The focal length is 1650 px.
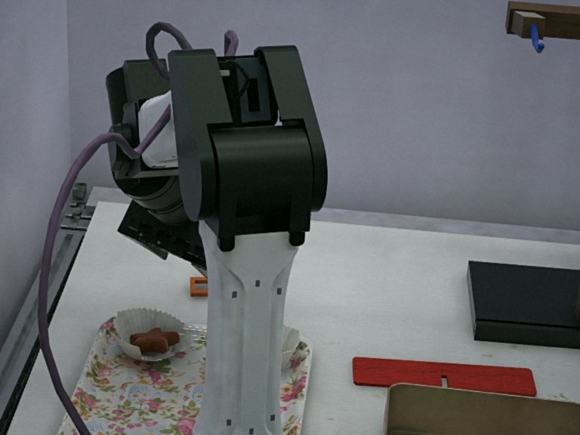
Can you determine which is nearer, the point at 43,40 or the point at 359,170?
the point at 43,40

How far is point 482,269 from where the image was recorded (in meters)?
1.825

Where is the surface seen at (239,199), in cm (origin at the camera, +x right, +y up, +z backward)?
(-3.5, 1.2, -111.7)

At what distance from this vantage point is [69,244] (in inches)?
74.74

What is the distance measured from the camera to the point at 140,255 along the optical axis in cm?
184.0

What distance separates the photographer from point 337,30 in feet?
6.182

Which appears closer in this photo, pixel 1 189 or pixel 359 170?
pixel 1 189

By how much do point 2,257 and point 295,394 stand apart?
354 millimetres

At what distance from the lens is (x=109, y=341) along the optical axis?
1.646 meters

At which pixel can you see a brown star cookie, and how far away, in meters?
(155, 337), 1.625 meters

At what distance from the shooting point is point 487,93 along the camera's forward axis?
190.9 centimetres

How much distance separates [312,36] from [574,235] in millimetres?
397

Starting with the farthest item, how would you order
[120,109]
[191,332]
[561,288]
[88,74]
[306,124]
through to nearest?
[88,74] → [561,288] → [191,332] → [120,109] → [306,124]

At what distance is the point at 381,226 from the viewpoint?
195.5 centimetres

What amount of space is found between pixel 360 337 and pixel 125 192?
0.383 metres

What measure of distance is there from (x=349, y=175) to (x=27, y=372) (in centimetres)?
50.2

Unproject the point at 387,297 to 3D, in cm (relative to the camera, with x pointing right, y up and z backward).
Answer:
(10.6, -8.7, -179.1)

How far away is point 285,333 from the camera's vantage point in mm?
1649
